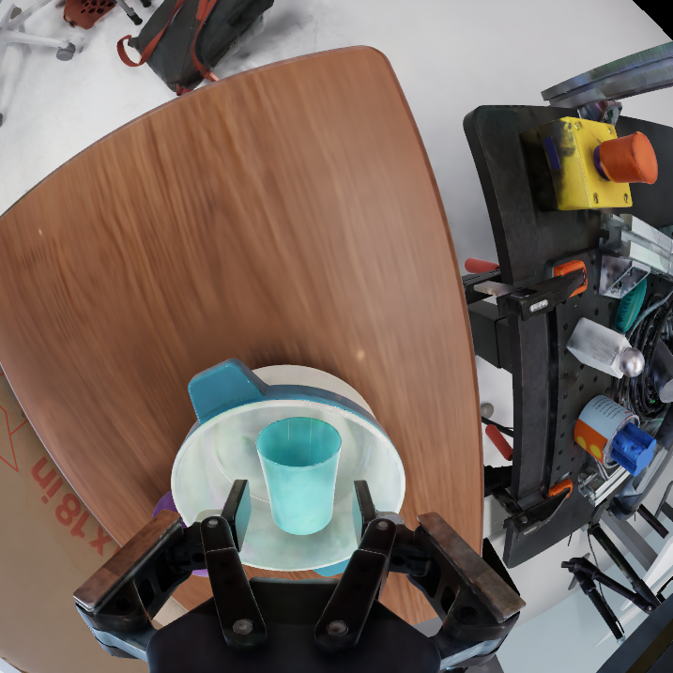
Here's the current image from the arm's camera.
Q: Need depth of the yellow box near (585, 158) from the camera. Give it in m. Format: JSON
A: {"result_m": 0.15}
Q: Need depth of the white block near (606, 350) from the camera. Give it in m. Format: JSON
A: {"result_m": 0.20}
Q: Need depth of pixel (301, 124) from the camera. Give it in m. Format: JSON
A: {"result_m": 0.15}
